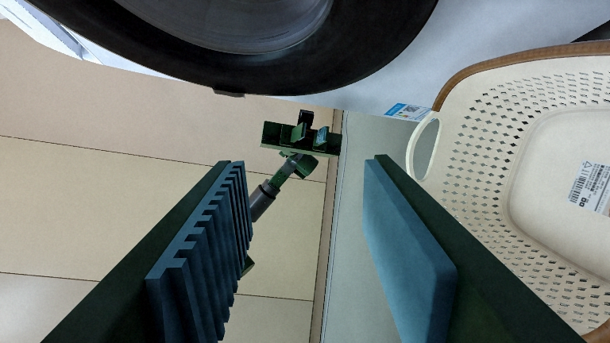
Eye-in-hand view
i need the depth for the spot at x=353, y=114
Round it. From the viewpoint of this photo, the spot at x=353, y=114 is 5 feet away.
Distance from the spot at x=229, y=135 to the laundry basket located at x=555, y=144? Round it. The straight-line distance between the laundry basket located at x=555, y=144 and the spot at x=229, y=135 is 4 feet.
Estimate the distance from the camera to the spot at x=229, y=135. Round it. The depth of the spot at x=229, y=135 is 5 feet.
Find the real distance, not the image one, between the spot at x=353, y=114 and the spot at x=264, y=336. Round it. The direct distance between the spot at x=353, y=114 and the spot at x=264, y=336 works out to 4 feet.
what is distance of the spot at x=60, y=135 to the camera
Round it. In camera coordinates, the spot at x=60, y=135 has a depth of 5 feet.
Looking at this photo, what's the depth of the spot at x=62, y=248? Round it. The picture puts the spot at x=62, y=248 at a depth of 4 feet.
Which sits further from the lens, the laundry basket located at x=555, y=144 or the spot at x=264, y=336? In this photo, of the spot at x=264, y=336 and the laundry basket located at x=555, y=144, the more distant one is the spot at x=264, y=336.
